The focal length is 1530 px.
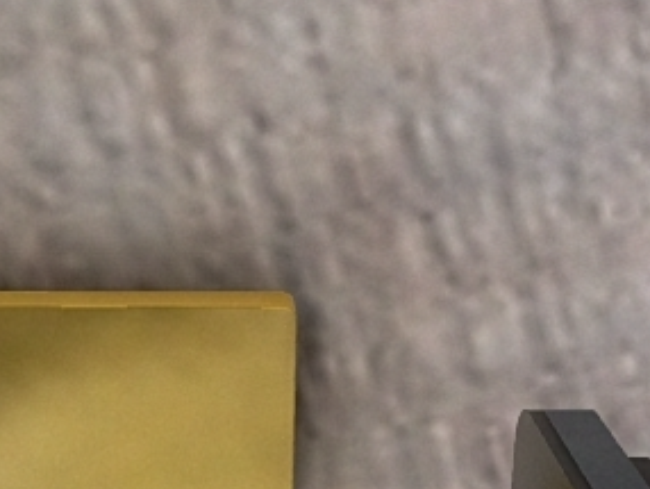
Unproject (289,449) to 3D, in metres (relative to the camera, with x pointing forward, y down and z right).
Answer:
(0.166, 0.022, -0.004)

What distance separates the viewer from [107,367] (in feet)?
0.532

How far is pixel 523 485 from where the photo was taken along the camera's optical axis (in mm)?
152

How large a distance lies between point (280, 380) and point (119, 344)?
0.70 inches

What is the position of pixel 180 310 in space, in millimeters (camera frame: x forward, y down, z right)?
(161, 7, -15)

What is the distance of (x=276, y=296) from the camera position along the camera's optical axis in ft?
0.543

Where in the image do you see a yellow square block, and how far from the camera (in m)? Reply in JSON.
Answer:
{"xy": [148, 390], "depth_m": 0.163}

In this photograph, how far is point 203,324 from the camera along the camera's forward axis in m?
0.162

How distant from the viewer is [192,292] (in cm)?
16.6

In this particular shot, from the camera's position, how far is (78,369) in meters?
0.162

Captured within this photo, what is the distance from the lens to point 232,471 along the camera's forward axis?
6.54 inches

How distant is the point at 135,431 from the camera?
6.46 inches

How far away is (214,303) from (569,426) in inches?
1.56
